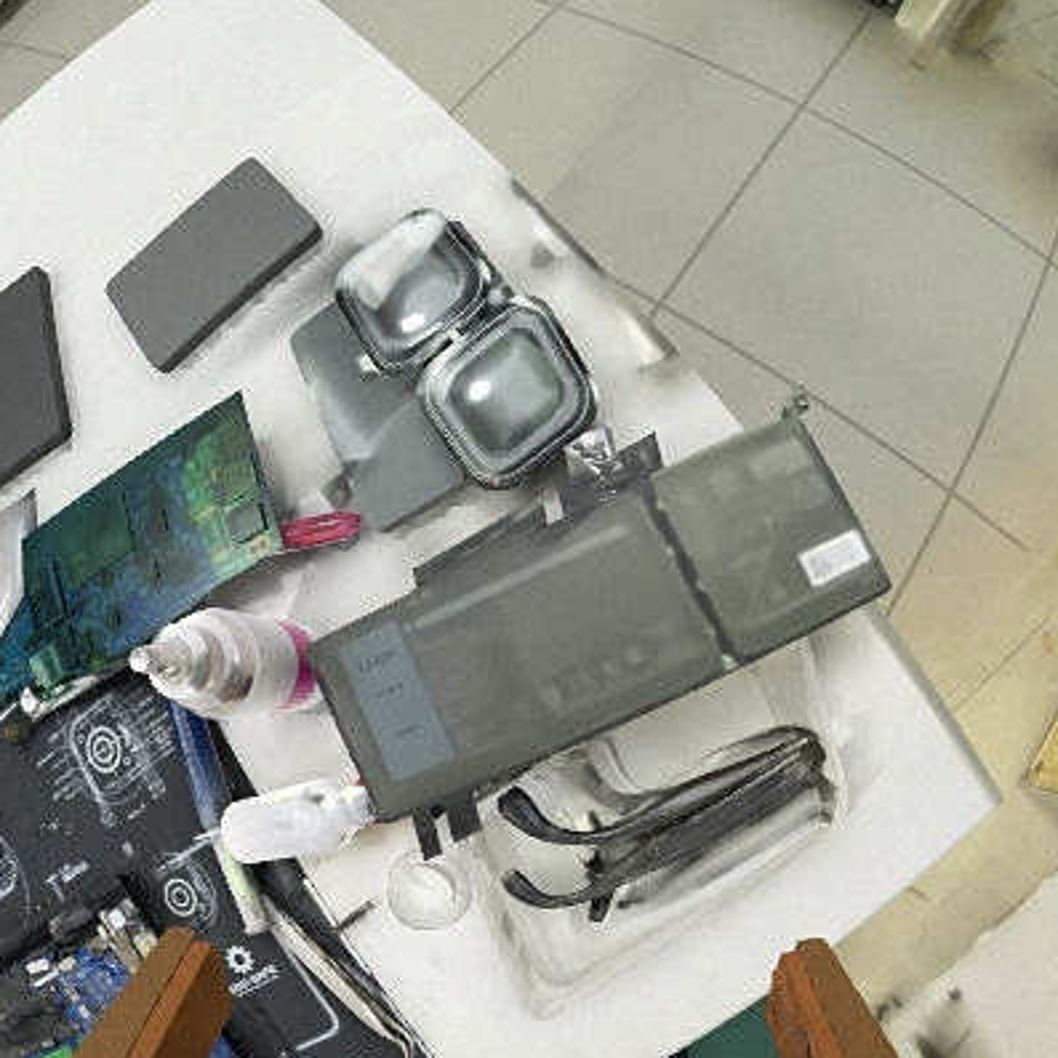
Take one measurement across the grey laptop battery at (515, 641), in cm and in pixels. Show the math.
Actual size: about 20.8 cm
Endpoints: (343, 743), (825, 460)
Size in the image = sqrt((825 - 343)^2 + (743 - 460)^2) = 559 px
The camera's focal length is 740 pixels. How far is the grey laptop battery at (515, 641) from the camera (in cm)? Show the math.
Distance from the camera = focal length * actual size / size in the image = 740 * 20.8 / 559 = 27.5 cm
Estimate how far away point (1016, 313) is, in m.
1.144
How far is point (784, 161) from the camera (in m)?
1.229
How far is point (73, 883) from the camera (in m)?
0.324
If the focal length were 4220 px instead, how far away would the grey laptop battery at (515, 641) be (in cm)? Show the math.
Distance from the camera = focal length * actual size / size in the image = 4220 * 20.8 / 559 = 157.0 cm
